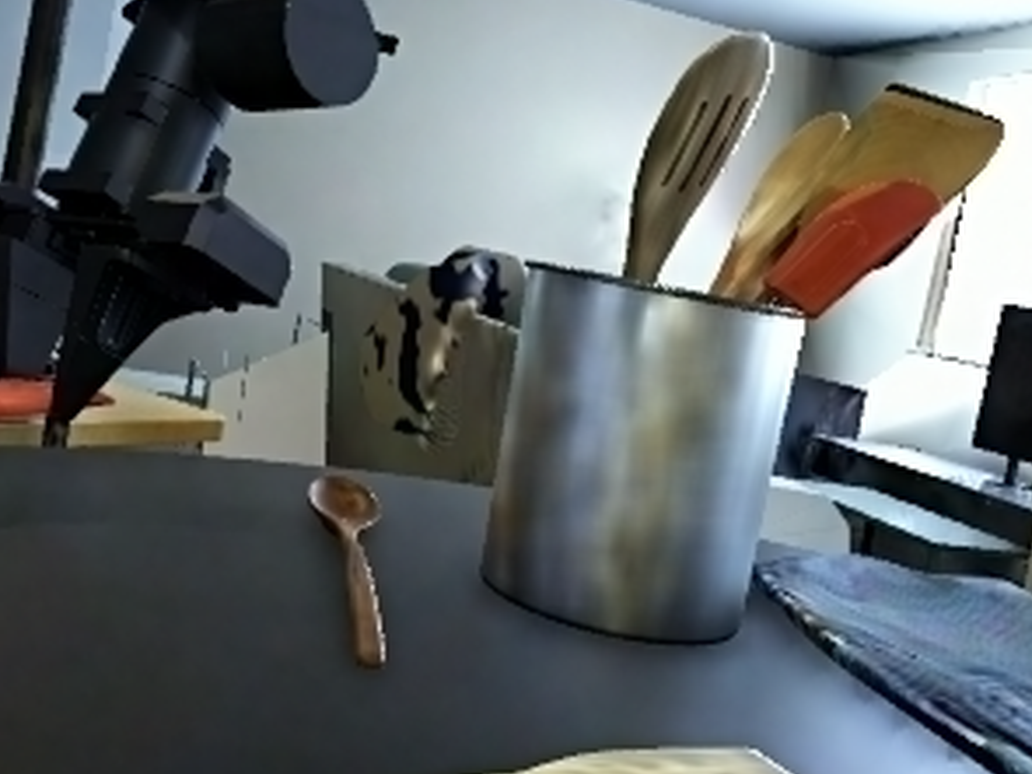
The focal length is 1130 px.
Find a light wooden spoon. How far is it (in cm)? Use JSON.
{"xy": [792, 183], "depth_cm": 62.3}
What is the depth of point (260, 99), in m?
0.502
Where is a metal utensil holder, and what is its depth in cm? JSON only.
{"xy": [613, 411], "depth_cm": 49.6}
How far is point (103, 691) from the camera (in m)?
0.353
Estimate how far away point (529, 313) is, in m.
0.536
